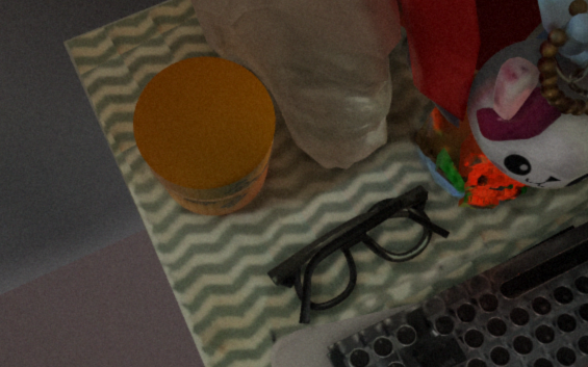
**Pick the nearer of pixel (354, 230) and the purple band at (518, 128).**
The purple band at (518, 128)

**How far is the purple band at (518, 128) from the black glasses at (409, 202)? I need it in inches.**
6.3 inches

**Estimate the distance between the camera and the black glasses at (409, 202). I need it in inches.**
21.5 inches

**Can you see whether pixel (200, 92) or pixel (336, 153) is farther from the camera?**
Pixel (336, 153)

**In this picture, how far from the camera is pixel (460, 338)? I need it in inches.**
20.4 inches

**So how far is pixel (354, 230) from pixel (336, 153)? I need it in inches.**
2.6 inches

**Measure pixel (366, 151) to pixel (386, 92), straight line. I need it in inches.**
2.0 inches

